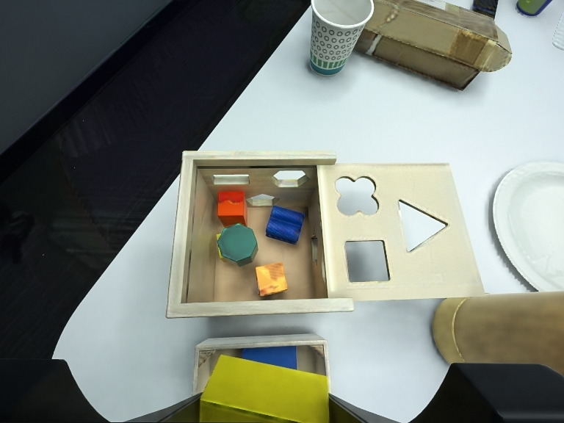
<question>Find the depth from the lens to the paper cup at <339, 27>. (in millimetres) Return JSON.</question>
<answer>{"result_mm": 352}</answer>
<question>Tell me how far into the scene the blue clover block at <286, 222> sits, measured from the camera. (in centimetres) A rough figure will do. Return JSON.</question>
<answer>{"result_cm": 31}</answer>
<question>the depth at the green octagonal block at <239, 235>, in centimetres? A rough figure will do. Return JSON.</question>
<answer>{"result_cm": 27}</answer>
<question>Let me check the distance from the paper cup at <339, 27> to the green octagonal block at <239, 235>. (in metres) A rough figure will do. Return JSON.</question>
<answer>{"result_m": 0.31}</answer>
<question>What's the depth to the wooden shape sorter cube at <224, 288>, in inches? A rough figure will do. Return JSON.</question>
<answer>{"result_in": 12}</answer>
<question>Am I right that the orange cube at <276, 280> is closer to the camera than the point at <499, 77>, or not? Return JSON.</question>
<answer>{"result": true}</answer>
